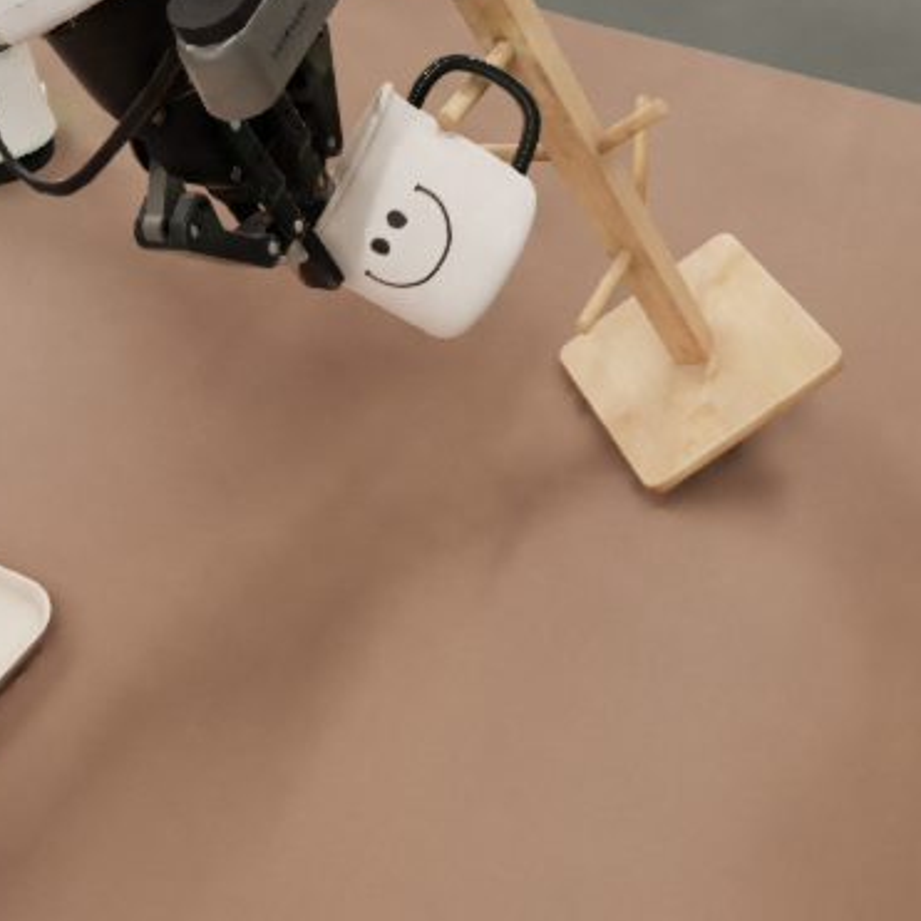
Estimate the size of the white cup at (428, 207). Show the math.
Physical size ≈ 12.3 cm
Edges: (375, 302), (506, 70)
Apparent size = √((506 − 375)² + (302 − 70)²) = 266 px
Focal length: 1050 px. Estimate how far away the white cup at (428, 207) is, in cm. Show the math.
Distance = focal length × physical size / apparent size = 1050 × 12.3 / 266 = 48.6 cm
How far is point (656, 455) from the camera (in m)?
0.729
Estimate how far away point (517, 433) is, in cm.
76.5
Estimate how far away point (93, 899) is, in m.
0.499
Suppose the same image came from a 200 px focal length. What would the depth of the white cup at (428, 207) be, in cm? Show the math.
Distance = focal length × physical size / apparent size = 200 × 12.3 / 266 = 9.2 cm
